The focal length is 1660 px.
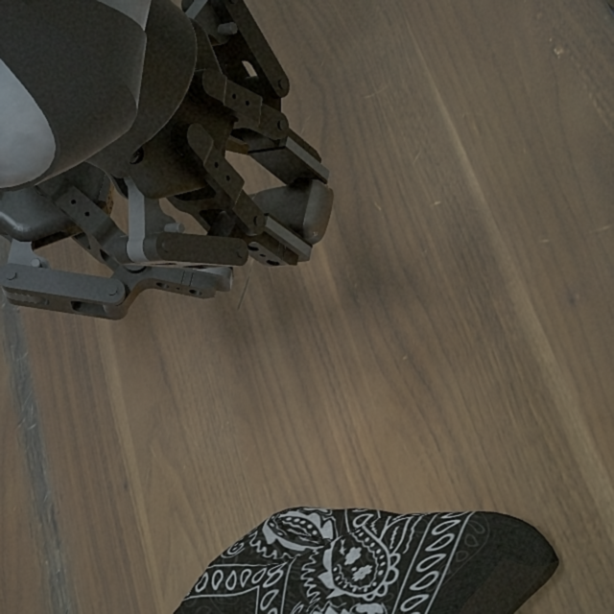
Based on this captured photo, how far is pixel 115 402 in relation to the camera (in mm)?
1062

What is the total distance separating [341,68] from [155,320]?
20.0cm

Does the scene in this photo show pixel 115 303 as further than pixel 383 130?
No

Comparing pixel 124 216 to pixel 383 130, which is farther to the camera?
pixel 124 216

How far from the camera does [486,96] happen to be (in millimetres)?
935

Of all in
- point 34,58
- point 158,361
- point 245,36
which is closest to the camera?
point 34,58

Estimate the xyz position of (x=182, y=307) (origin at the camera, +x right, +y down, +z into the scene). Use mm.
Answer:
(-79, 0, 1054)

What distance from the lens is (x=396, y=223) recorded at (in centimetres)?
94.4

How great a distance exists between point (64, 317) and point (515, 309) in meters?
0.40

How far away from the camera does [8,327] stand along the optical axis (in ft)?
3.90

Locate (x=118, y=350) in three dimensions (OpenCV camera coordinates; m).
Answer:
(-0.123, 0.029, 1.083)

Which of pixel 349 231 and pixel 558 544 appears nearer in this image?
pixel 558 544

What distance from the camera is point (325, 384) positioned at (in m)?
0.93

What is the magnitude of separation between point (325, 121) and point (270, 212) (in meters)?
0.27

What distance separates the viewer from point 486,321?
86.4 centimetres

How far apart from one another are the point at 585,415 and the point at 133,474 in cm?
33.3

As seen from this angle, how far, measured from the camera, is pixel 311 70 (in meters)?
1.06

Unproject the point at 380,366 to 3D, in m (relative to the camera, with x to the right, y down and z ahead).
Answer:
(0.040, 0.032, 0.906)

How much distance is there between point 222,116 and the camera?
718 millimetres

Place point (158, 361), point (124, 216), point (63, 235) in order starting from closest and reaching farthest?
point (63, 235) < point (158, 361) < point (124, 216)

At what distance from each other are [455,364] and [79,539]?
0.972 ft

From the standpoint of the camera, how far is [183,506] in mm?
973

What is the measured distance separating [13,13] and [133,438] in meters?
0.61
